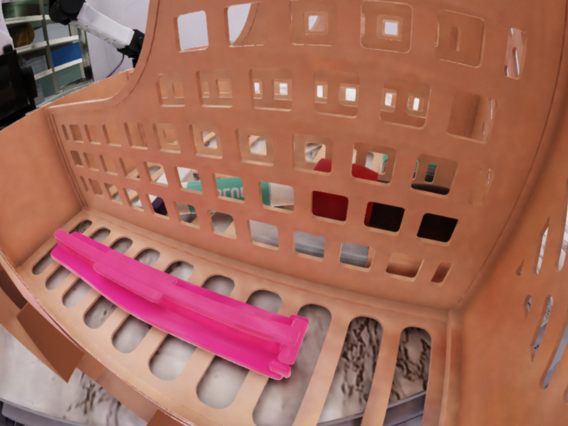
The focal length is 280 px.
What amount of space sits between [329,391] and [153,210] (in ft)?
0.412

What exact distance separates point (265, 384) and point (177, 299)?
0.048m

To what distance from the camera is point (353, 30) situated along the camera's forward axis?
5.9cm

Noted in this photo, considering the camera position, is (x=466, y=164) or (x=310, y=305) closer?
(x=466, y=164)

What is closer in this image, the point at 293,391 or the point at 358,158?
the point at 293,391

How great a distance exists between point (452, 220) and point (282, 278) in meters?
0.087

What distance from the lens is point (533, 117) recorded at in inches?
2.01

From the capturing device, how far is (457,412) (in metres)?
0.068

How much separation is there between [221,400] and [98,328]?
0.223 feet

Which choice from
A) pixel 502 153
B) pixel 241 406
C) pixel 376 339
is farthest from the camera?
pixel 376 339

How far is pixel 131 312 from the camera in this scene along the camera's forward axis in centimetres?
10.6

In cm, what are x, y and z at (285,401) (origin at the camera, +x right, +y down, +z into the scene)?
(0.1, 7.1, 8.8)

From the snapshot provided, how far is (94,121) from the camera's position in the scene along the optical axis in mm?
117

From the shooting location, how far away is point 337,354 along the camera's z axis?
9.9cm

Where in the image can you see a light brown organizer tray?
(441, 38)

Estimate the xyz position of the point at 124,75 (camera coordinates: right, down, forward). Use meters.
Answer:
(-0.134, -0.114, 0.186)

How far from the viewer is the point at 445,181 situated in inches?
6.01

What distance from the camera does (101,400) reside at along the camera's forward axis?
0.080 meters

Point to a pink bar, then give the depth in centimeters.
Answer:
(245, 336), 9.4 centimeters
